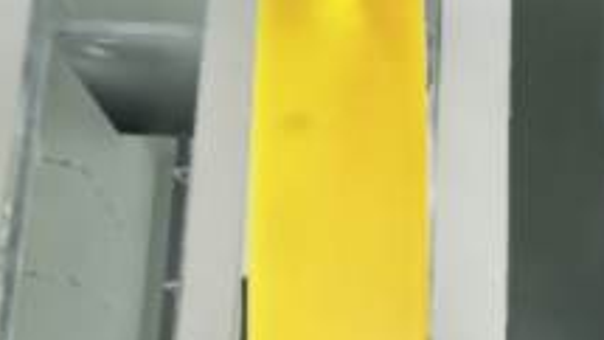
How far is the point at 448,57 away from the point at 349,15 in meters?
0.066

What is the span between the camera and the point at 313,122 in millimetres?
96

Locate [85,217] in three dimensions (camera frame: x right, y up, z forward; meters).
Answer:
(-0.061, -0.014, 0.225)

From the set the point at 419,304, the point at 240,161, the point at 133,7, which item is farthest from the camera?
the point at 133,7

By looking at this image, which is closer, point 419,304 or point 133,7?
point 419,304

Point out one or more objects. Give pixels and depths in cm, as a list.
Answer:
- bread slice (302, 332): 9.0 cm

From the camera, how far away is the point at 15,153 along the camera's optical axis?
16.2cm

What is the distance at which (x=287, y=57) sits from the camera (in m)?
0.101

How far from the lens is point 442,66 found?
16.4 cm

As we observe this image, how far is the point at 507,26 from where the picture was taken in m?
0.166

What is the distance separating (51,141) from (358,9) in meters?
0.116

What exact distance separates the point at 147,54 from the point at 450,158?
0.266 feet

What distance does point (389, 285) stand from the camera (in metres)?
0.092

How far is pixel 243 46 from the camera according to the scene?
0.166 meters

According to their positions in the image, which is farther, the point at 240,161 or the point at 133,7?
the point at 133,7

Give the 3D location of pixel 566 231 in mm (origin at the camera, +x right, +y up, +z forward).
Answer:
(50, -12, 154)

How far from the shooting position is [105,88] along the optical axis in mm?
219
